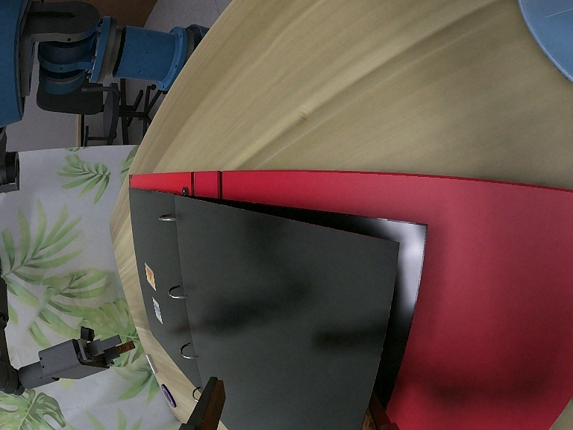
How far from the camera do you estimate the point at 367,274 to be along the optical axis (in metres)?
0.087

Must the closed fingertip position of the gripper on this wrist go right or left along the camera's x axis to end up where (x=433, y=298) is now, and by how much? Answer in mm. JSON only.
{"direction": "right", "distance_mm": 66}

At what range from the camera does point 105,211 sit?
69.9 cm

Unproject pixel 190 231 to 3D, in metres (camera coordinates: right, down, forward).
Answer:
(-0.081, 0.013, 0.212)

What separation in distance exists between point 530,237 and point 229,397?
0.875 feet

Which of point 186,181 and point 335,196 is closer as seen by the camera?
point 335,196

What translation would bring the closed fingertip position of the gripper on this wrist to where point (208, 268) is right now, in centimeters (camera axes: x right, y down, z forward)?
(-6.0, -5.2, 7.5)

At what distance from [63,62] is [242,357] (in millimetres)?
476

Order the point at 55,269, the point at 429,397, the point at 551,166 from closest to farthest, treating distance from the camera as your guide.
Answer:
the point at 551,166, the point at 429,397, the point at 55,269

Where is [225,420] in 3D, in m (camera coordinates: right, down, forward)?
(-0.072, 0.244, 0.242)

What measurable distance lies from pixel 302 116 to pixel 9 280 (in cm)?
82.1

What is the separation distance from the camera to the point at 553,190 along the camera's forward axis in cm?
6.4

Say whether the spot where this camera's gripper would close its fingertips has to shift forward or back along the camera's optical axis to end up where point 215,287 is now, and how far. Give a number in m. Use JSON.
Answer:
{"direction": "forward", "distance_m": 0.069}

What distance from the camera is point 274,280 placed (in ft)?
0.423

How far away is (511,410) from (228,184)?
0.236 m

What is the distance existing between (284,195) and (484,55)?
133 mm

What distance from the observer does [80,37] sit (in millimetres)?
243

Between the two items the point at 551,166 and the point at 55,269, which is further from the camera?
the point at 55,269

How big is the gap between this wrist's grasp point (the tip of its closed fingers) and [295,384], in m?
0.011

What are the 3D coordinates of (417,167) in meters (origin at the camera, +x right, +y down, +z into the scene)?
(0.060, -0.022, 0.109)

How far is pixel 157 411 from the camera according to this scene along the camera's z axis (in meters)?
0.553

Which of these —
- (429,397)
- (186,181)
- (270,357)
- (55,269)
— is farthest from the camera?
(55,269)

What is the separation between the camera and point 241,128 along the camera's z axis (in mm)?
188

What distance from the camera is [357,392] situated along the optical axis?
3.69 inches

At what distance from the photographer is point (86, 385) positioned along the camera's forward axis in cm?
45.6

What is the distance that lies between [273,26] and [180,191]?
184 mm

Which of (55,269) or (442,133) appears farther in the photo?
(55,269)
